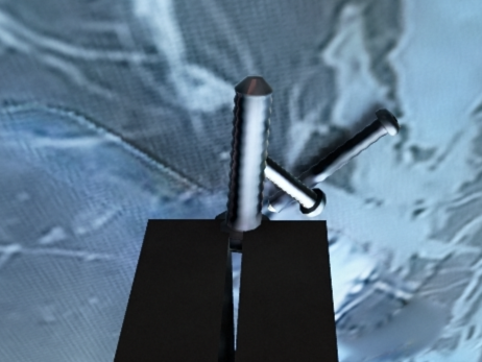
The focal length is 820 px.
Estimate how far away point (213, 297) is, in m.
0.060
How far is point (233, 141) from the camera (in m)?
0.065
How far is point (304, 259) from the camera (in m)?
0.064
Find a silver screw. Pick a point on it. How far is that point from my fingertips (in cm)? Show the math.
Where the fingertips would meet: at (243, 267), depth ≈ 7.7 cm
Silver screw: at (249, 131), depth ≈ 6.4 cm
Ahead = object depth − fingertip depth = 6.4 − 7.7 = -1.3 cm
Right of the fingertips ≈ 0.1 cm
Down from the fingertips ≈ -1.3 cm
Distance = √(ahead² + right² + down²) = √((-1.3)² + 0.1² + (-1.3)²) = 1.8 cm
